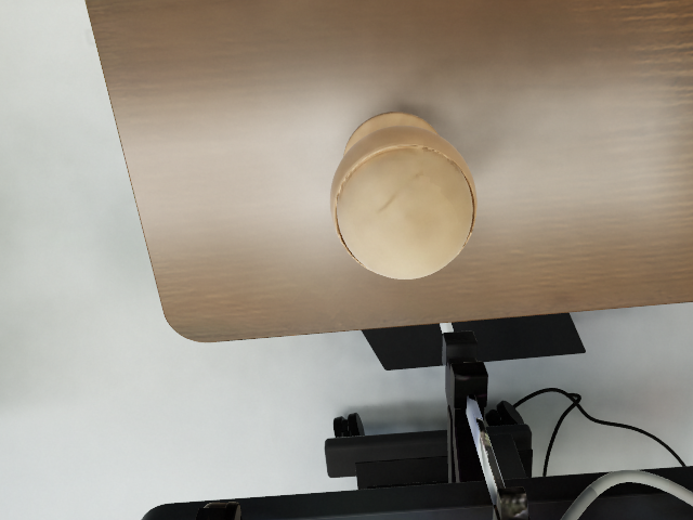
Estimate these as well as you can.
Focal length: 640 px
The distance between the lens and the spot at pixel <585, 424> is 118.3cm.
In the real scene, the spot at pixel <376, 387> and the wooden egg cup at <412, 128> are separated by 98.6cm, point to point.
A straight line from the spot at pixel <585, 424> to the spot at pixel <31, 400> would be 101.3cm long.
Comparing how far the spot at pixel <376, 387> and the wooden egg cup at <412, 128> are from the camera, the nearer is the wooden egg cup at <412, 128>.
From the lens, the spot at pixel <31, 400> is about 116.7cm away.
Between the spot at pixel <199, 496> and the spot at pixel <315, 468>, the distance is 23.9cm.
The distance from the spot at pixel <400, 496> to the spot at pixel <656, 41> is 22.7cm.
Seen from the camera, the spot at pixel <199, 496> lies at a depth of 126.3cm.
